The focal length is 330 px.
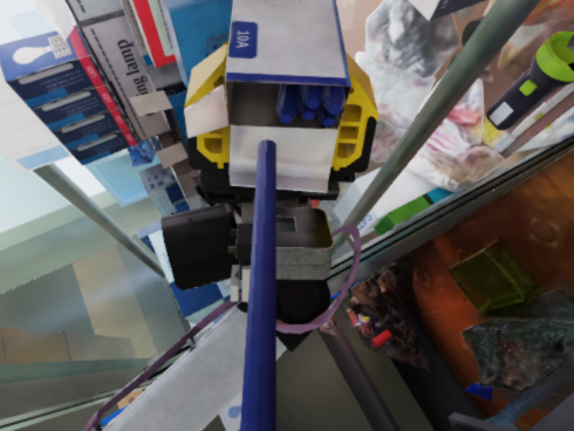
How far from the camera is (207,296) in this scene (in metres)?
0.767

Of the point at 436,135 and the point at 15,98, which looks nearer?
the point at 15,98

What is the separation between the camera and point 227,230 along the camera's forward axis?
28.7 cm

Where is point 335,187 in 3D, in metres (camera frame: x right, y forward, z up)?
(0.035, 0.241, 0.020)

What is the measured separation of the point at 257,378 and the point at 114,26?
36.4 cm

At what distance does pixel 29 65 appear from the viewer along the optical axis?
1.021ft

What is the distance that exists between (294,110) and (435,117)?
11.8 cm

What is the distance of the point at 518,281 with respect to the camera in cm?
119.9

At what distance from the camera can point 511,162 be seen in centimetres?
97.5

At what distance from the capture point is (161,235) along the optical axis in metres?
0.809

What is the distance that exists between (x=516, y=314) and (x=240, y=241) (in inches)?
61.23

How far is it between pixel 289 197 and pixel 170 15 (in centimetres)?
17.6

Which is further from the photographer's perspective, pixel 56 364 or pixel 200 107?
pixel 56 364

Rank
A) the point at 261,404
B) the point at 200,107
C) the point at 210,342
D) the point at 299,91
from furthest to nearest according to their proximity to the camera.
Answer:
the point at 210,342, the point at 299,91, the point at 200,107, the point at 261,404

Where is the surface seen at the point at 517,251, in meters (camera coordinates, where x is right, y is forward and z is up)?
(0.828, 1.225, -0.129)

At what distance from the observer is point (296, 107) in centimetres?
16.4

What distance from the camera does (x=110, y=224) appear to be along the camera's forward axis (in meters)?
0.748
